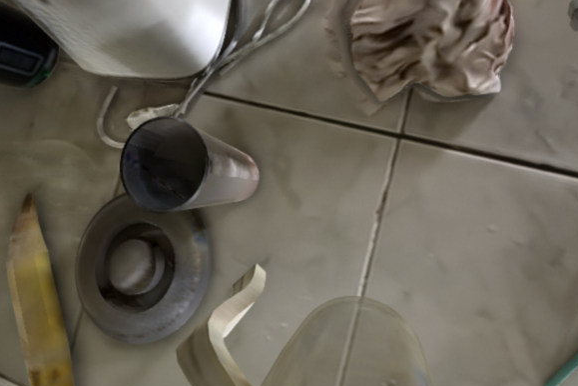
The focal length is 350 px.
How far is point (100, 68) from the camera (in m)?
0.324
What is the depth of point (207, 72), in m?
0.331
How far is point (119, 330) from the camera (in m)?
0.311
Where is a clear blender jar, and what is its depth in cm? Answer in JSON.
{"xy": [359, 379], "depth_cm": 16.6}
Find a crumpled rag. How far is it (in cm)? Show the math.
Pixel: (387, 20)
Edges: (348, 50), (511, 13)
Size in pixels = sqrt((511 - 348)^2 + (50 - 13)^2) = 167 px
Real size: about 13.3 cm
Depth = focal length * real size / size in pixels = 350 * 13.3 / 167 = 27.9 cm
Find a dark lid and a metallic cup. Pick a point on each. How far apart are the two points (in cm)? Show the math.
Dark lid: pixel (152, 255), depth: about 31.0 cm
Metallic cup: pixel (151, 176), depth: about 25.5 cm
Difference in the image plane: about 8.0 cm
Depth difference = 31.0 - 25.5 = 5.5 cm
Distance = sqrt(difference in the image plane^2 + depth difference^2) = sqrt(8.0^2 + 5.5^2) = 9.7 cm
